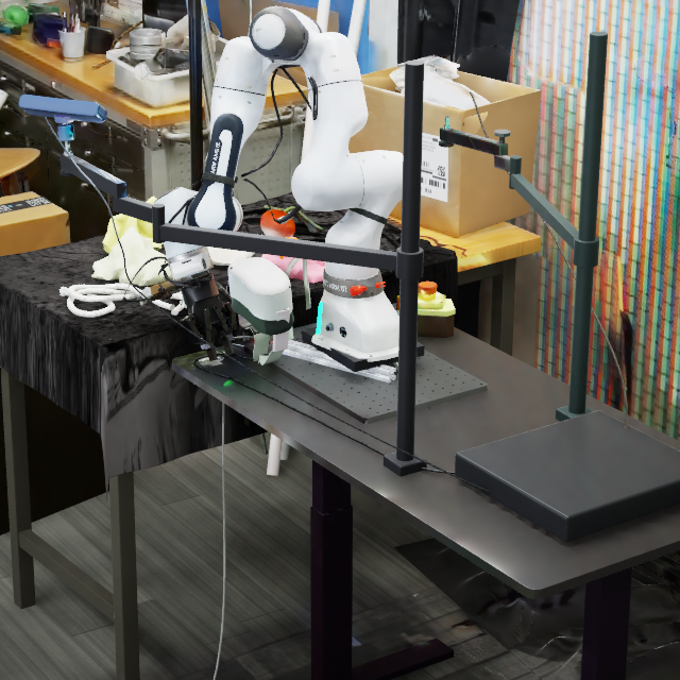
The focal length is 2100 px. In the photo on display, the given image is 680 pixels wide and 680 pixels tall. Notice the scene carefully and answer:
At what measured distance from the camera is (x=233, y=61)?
13.972 feet

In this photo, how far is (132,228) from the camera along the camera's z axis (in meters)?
4.676

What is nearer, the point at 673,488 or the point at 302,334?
the point at 673,488

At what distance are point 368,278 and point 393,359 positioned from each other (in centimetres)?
17.2

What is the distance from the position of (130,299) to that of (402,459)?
0.929 meters

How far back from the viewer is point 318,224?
197.36 inches

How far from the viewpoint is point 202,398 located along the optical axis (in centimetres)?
449.8

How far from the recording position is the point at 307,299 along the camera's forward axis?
429.5 centimetres

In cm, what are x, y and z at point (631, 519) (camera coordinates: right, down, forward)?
(51.2, 31.4, 368.3)

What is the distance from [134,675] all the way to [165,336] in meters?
0.810

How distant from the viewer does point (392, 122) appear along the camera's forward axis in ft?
16.414

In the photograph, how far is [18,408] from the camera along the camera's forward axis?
485.4 cm

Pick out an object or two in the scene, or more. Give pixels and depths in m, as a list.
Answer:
- white plastic bin [159,84]: 5.598 m

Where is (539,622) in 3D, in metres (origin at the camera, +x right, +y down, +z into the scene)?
(0.475, 0.673, 4.999)

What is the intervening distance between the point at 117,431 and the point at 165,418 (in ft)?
0.380

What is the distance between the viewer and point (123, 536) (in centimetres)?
452.9

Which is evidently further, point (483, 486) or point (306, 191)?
point (306, 191)
